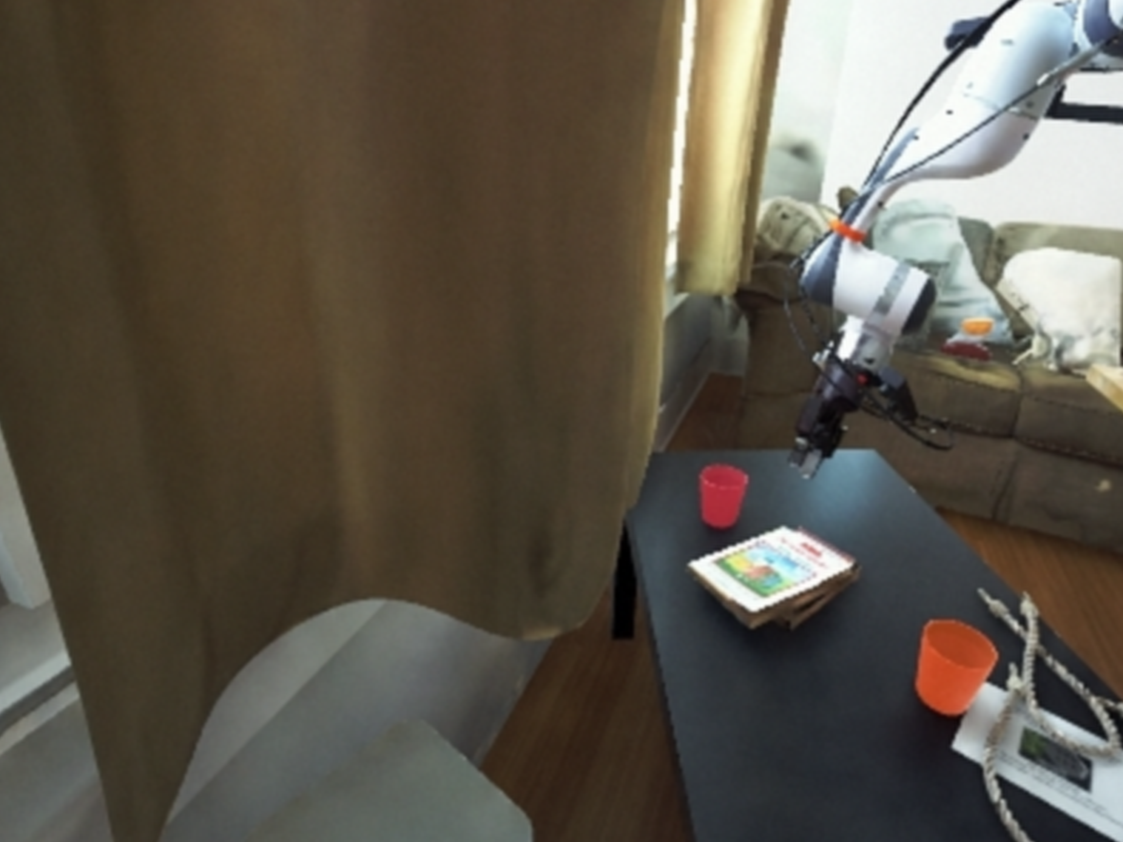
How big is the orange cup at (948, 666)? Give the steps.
Real size ≈ 10.3 cm
Edges: (929, 705), (969, 625)
Size in pixels = √((969 - 929)² + (705 - 625)²) = 89 px
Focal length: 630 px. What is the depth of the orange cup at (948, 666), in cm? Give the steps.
Depth = focal length · real size / size in pixels = 630 · 10.3 / 89 = 72.9 cm
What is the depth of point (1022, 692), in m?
0.741
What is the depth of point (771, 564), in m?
0.903
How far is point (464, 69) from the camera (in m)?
0.339
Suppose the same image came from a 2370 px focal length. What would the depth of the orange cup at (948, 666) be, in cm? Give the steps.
Depth = focal length · real size / size in pixels = 2370 · 10.3 / 89 = 274.3 cm
